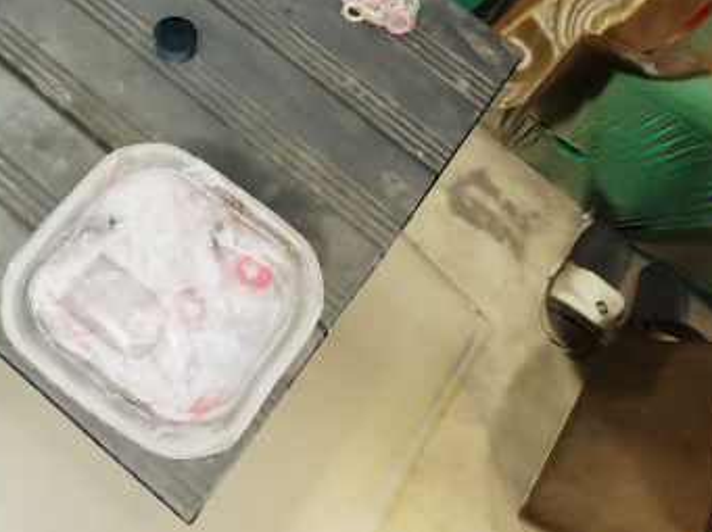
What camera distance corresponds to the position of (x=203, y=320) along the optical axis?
22.5cm

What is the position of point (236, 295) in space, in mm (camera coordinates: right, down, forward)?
(-68, 16, 235)

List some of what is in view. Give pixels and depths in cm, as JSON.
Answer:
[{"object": "white tub", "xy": [143, 428], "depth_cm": 21.0}]

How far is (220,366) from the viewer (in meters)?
0.23

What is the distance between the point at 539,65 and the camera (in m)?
0.77

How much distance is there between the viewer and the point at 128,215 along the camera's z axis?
0.732ft

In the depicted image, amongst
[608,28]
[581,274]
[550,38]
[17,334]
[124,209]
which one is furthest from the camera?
[581,274]

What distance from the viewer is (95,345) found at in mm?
211

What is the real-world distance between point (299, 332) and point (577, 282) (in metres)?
0.76

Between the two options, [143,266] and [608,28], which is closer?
[143,266]

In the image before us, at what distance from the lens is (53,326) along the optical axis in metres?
0.20

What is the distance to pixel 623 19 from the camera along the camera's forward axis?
65.9 centimetres

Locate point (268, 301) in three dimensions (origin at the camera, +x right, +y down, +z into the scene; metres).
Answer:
(-0.053, 0.020, 0.246)

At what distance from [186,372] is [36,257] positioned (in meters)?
0.10

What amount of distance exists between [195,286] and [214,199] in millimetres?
62

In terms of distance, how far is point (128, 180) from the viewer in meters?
0.23

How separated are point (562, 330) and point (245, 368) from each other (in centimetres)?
77.1

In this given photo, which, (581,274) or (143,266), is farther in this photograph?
(581,274)
